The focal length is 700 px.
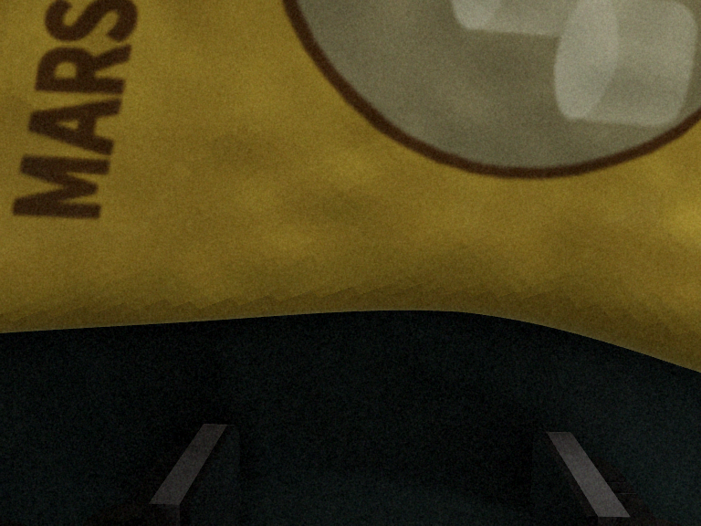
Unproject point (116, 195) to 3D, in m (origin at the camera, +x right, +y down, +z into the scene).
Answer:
(-0.041, -0.012, 0.123)

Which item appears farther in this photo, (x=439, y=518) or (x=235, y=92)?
(x=439, y=518)

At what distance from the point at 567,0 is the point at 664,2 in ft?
0.056

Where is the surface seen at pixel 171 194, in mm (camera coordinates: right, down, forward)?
(-31, -12, 122)

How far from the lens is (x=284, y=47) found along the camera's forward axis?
0.119m

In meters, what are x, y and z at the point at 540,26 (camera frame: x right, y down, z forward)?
(0.032, -0.040, 0.118)

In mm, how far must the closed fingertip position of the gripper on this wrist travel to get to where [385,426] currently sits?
11

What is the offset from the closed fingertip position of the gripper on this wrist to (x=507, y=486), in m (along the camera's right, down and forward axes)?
(0.027, 0.004, 0.006)

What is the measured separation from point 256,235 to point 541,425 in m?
0.077

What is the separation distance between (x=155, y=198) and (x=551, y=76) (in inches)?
2.81

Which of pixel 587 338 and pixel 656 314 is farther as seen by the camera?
pixel 587 338

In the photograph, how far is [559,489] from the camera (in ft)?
0.411

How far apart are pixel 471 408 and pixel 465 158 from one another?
0.061m

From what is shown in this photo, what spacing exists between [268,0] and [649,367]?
0.361 ft

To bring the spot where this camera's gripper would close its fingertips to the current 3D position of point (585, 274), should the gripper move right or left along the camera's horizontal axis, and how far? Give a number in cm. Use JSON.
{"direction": "right", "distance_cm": 3.5}

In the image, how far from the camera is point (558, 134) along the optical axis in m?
0.119

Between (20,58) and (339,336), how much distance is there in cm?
8.3

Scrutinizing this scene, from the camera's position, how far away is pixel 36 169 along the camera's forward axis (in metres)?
0.124

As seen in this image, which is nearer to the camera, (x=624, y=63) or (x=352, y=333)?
(x=624, y=63)

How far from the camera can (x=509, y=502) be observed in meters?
0.152

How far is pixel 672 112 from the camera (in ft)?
0.391

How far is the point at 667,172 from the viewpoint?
0.395 feet

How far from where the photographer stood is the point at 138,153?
122mm

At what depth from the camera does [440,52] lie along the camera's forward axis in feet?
0.387
